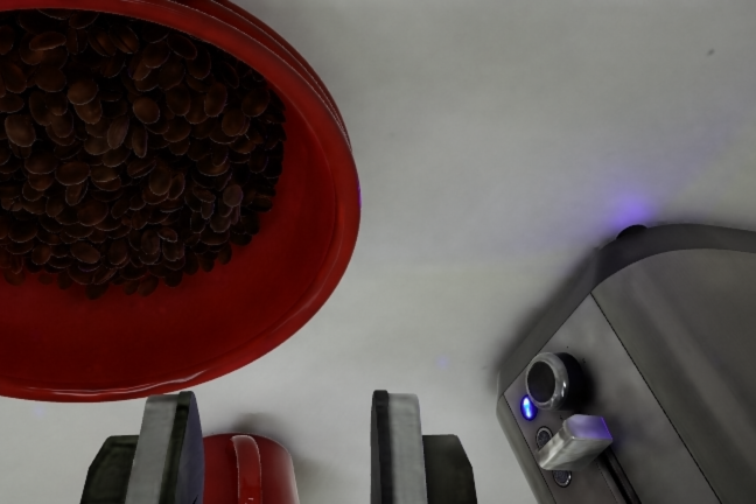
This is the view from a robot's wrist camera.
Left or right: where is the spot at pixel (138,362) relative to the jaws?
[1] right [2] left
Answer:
[2] left
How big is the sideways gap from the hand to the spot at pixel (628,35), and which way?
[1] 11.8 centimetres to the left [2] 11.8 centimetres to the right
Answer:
[2] 11.8 centimetres to the right
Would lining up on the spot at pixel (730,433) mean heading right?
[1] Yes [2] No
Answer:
[1] Yes
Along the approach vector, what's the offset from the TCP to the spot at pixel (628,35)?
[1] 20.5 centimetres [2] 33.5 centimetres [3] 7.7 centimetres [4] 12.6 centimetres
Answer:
[1] 20.5 centimetres
